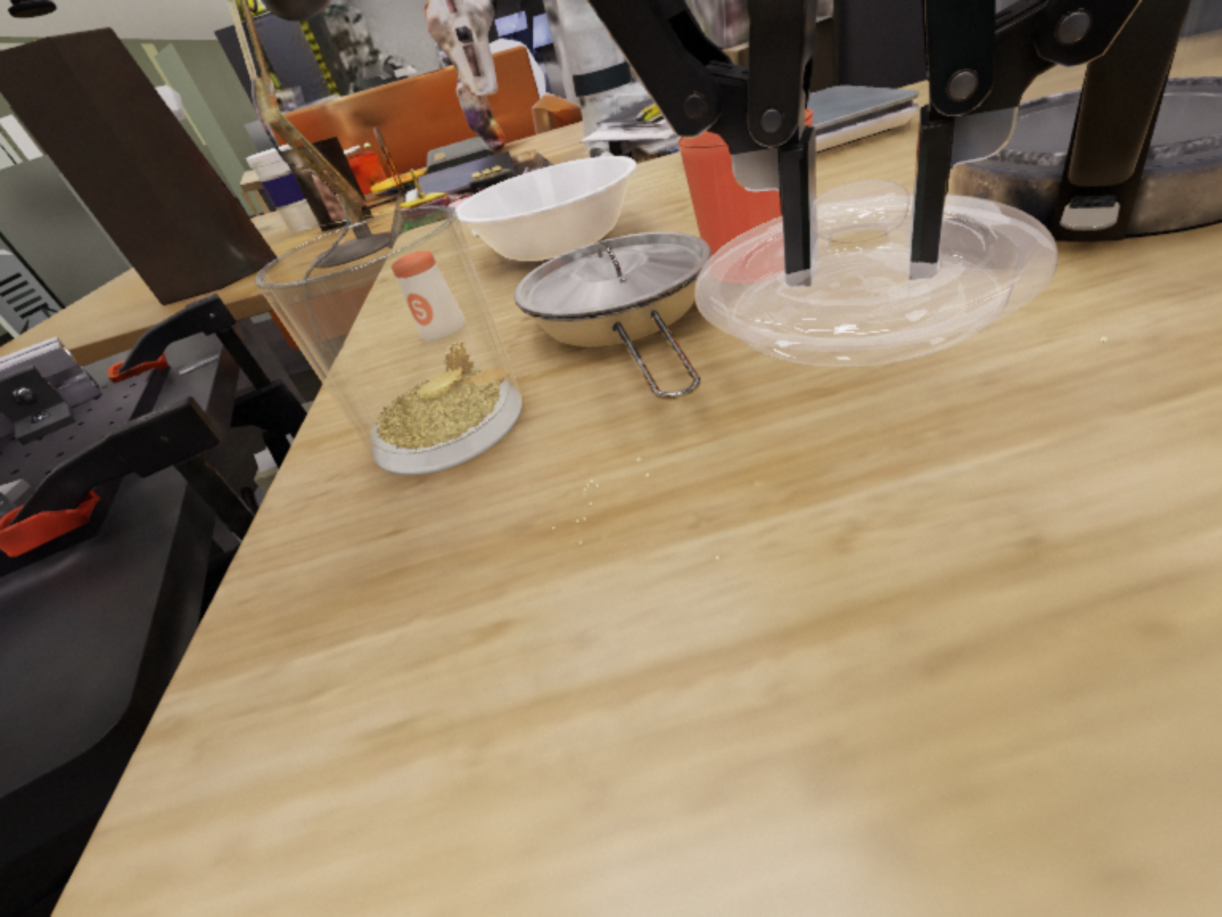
Operator: Can you estimate how wide the dark brown panel located at (167, 217) actually is? Reply in plain English.
Robot: 195 mm or so.
Operator: Is the silver pan located at (565, 330) or the dark brown panel located at (167, 217) the nearer one? Reply in plain English.
Robot: It looks like the silver pan is nearer.
Operator: Not the pixel distance, the real one: how far is the silver pan located at (565, 330) from the clear container located at (427, 303)? Reply in plain English.
Robot: It comes to 107 mm.
Operator: is the clear container located at (427, 303) over 40 mm wide
Robot: Yes.
